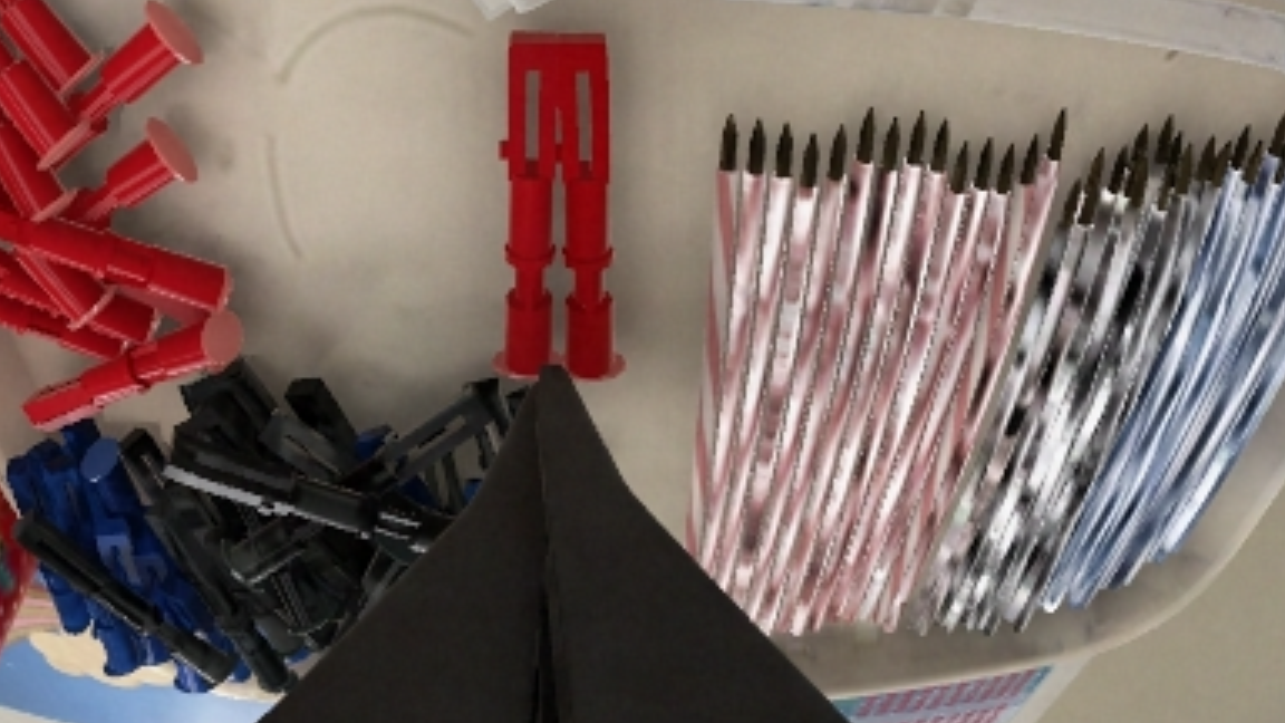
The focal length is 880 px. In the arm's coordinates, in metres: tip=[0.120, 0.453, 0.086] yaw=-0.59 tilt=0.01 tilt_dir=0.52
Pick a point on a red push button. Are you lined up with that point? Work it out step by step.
Red push button: pixel (537, 312)
Where the gripper would land: (548, 337)
Gap right in the picture ≈ -0.001 m
Gap up in the picture ≈ 0.005 m
Picture right, in the arm's axes = (cos(yaw), sin(yaw)) = (cos(-0.59), sin(-0.59)) = (0.831, -0.556)
Picture up, in the arm's axes = (-sin(yaw), cos(yaw)) = (0.556, 0.831)
Move = gap right × picture right + gap up × picture up = -0.001 × (0.831, -0.556) + 0.005 × (0.556, 0.831) = (0.002, 0.005) m
New position = tip + move = (0.120, 0.453) + (0.002, 0.005) = (0.122, 0.458) m
Distance to move = √(0.002² + 0.005²) = 0.005 m
Lined up (within 0.02 m)? 0.005 < 0.02, so yes
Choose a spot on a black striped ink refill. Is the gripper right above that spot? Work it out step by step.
Black striped ink refill: pixel (1025, 346)
Where the gripper would land: (548, 337)
Gap right in the picture ≈ 0.082 m
Gap up in the picture ≈ -0.004 m
Picture right, in the arm's axes = (cos(yaw), sin(yaw)) = (cos(-0.59), sin(-0.59)) = (0.831, -0.556)
Picture up, in the arm's axes = (-sin(yaw), cos(yaw)) = (0.556, 0.831)
Move = gap right × picture right + gap up × picture up = 0.082 × (0.831, -0.556) + (-0.004) × (0.556, 0.831) = (0.066, -0.049) m
New position = tip + move = (0.120, 0.453) + (0.066, -0.049) = (0.186, 0.404) m
Distance to move = √(0.066² + (-0.049)²) = 0.082 m
Lined up (within 0.02 m)? 0.082 ≥ 0.02, so no
